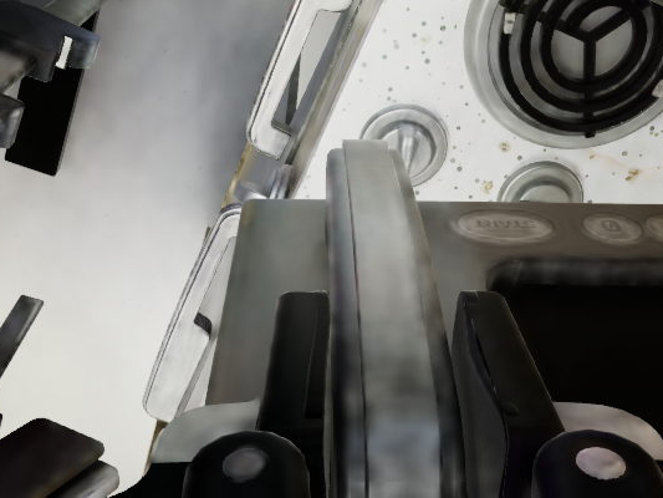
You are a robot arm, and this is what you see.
the spot at pixel [60, 24] z-depth (mm):
375
the spot at pixel [93, 245] z distance from camera (mm):
1173
depth of the spot at pixel [411, 65] (mm):
457
the spot at pixel [93, 245] to the spot at pixel [661, 95] straight line (mm):
902
nearer to lens (the spot at pixel [661, 95] / the spot at pixel [412, 440]):
spot at pixel [412, 440]
the spot at pixel [113, 380] range from camera (mm):
1302
depth reading for the spot at pixel [490, 446] (mm):
92
spatial distance the spot at pixel [411, 65] to the spot at pixel [113, 380] (mm):
986
